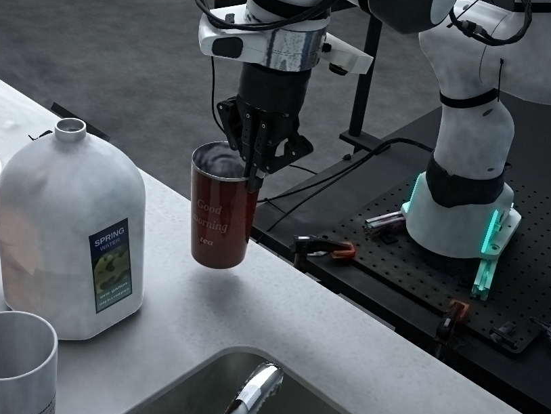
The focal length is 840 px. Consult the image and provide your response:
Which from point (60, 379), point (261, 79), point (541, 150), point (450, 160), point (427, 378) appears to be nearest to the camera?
point (261, 79)

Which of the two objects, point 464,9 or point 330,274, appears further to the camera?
point 330,274

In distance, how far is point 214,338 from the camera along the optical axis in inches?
40.14

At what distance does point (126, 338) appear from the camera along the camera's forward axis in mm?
1002

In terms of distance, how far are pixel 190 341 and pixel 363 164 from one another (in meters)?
0.750

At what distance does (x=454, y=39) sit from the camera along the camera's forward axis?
122.3 cm

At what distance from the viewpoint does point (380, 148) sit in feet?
4.607

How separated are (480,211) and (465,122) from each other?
0.155 meters

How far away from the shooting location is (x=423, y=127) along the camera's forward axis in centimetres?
181.8

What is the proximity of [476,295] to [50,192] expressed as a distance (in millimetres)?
737

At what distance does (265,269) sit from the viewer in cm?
114.2

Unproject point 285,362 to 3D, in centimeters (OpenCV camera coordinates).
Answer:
(1.2, 18.4, 100.0)

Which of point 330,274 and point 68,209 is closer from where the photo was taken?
point 68,209

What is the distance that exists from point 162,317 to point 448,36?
579 mm

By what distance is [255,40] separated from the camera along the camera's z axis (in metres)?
0.847

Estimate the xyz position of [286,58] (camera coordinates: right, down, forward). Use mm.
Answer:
(11, -150, 855)

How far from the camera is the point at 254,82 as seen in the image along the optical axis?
889 millimetres
